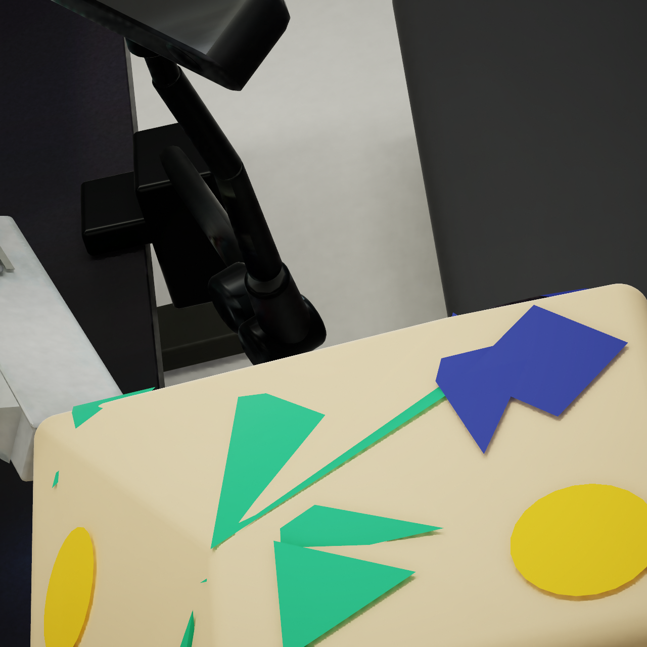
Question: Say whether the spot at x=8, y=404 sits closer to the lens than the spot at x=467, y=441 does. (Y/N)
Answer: N.

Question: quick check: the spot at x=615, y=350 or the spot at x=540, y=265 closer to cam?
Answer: The spot at x=615, y=350.

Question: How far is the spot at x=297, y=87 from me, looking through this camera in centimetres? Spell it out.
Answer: Two hundred seventy-two centimetres.

